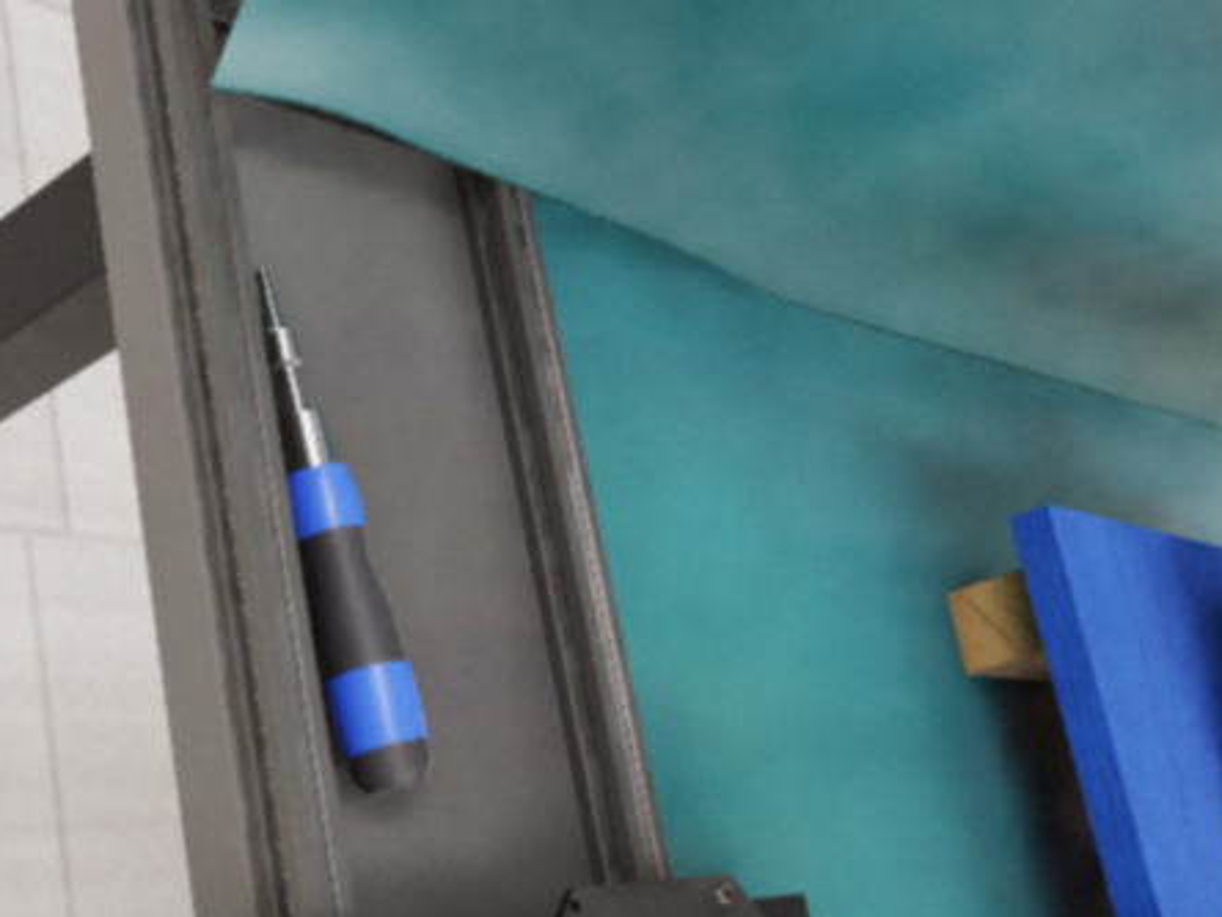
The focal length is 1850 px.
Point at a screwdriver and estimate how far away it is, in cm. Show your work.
Position in the image: (342, 587)
Edge pixels: (266, 270), (396, 790)
Size in the image = sqrt((396 - 266)^2 + (790 - 270)^2) = 536 px
Actual size ≈ 17.4 cm
Depth = focal length * actual size / size in the image = 1850 * 17.4 / 536 = 60.1 cm
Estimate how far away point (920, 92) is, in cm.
78.1
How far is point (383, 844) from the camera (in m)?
0.573
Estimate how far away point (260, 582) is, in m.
0.547
